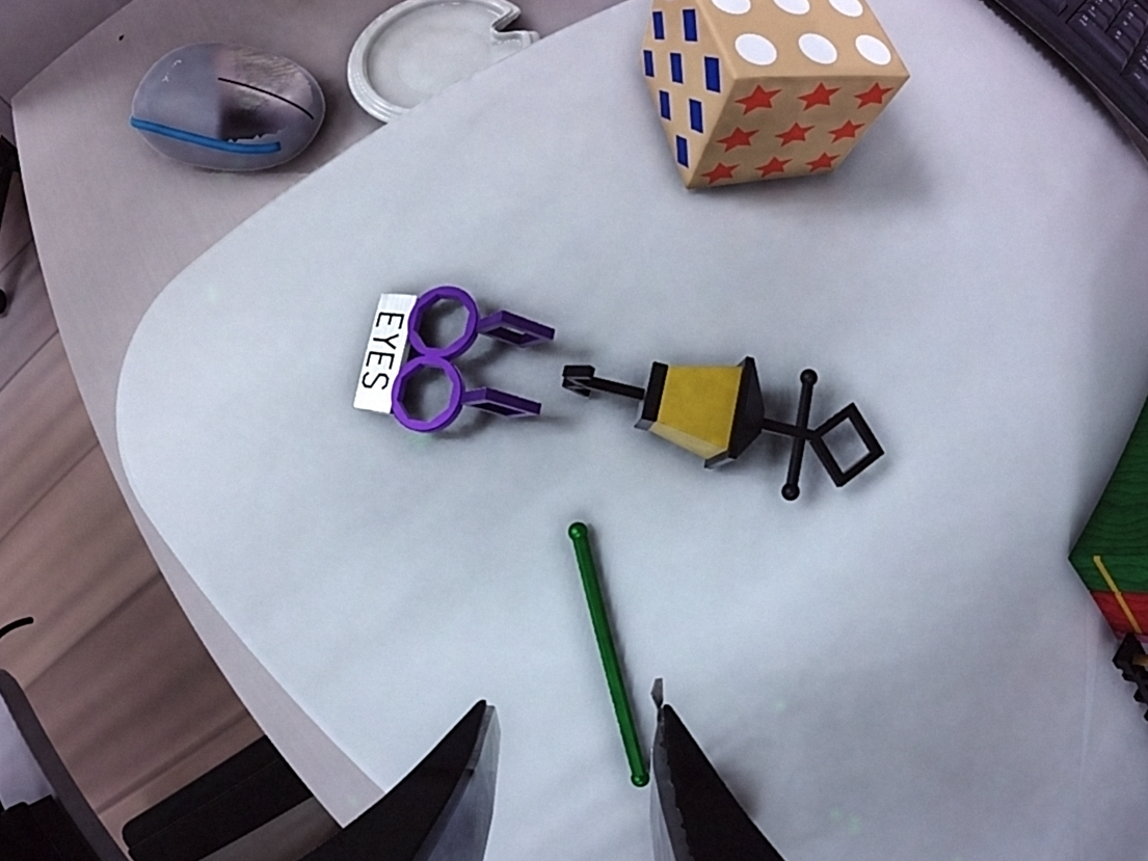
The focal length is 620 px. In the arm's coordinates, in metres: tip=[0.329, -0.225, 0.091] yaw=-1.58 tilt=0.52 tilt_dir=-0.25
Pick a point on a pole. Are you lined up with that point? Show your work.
Pole: at (616, 691)
Where the gripper would land: (561, 661)
Gap right in the picture ≈ 0.014 m
Gap up in the picture ≈ -0.007 m
Picture right, in the arm's axes = (cos(yaw), sin(yaw)) = (cos(-1.58), sin(-1.58)) = (-0.009, -1.000)
Picture up, in the arm's axes = (-sin(yaw), cos(yaw)) = (1.000, -0.009)
Move = gap right × picture right + gap up × picture up = 0.014 × (-0.009, -1.000) + (-0.007) × (1.000, -0.009) = (-0.007, -0.014) m
Target = tip + move = (0.329, -0.225) + (-0.007, -0.014) = (0.322, -0.239) m
Length of the move = √((-0.007)² + (-0.014)²) = 0.016 m
Lined up (within 0.02 m)? 0.016 < 0.02, so yes
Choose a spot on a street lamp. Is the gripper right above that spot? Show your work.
Street lamp: at (724, 398)
Where the gripper would land: (561, 661)
Gap right in the picture ≈ 0.039 m
Gap up in the picture ≈ 0.068 m
Picture right, in the arm's axes = (cos(yaw), sin(yaw)) = (cos(-1.58), sin(-1.58)) = (-0.009, -1.000)
Picture up, in the arm's axes = (-sin(yaw), cos(yaw)) = (1.000, -0.009)
Move = gap right × picture right + gap up × picture up = 0.039 × (-0.009, -1.000) + 0.068 × (1.000, -0.009) = (0.068, -0.040) m
Target = tip + move = (0.329, -0.225) + (0.068, -0.040) = (0.397, -0.265) m
Length of the move = √(0.068² + (-0.040)²) = 0.079 m
Lined up (within 0.02 m)? 0.079 ≥ 0.02, so no
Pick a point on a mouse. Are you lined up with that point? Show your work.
Mouse: at (232, 96)
Where the gripper would land: (561, 661)
Gap right in the picture ≈ -0.143 m
Gap up in the picture ≈ 0.204 m
Picture right, in the arm's axes = (cos(yaw), sin(yaw)) = (cos(-1.58), sin(-1.58)) = (-0.009, -1.000)
Picture up, in the arm's axes = (-sin(yaw), cos(yaw)) = (1.000, -0.009)
Move = gap right × picture right + gap up × picture up = -0.143 × (-0.009, -1.000) + 0.204 × (1.000, -0.009) = (0.205, 0.141) m
Target = tip + move = (0.329, -0.225) + (0.205, 0.141) = (0.534, -0.084) m
Length of the move = √(0.205² + 0.141²) = 0.249 m
Lined up (within 0.02 m)? 0.249 ≥ 0.02, so no
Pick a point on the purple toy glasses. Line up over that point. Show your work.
Purple toy glasses: at (383, 367)
Where the gripper would land: (561, 661)
Gap right in the picture ≈ -0.050 m
Gap up in the picture ≈ 0.080 m
Picture right, in the arm's axes = (cos(yaw), sin(yaw)) = (cos(-1.58), sin(-1.58)) = (-0.009, -1.000)
Picture up, in the arm's axes = (-sin(yaw), cos(yaw)) = (1.000, -0.009)
Move = gap right × picture right + gap up × picture up = -0.050 × (-0.009, -1.000) + 0.080 × (1.000, -0.009) = (0.080, 0.049) m
Target = tip + move = (0.329, -0.225) + (0.080, 0.049) = (0.409, -0.176) m
Length of the move = √(0.080² + 0.049²) = 0.094 m
Lined up already (within 0.02 m)? 0.094 ≥ 0.02, so no
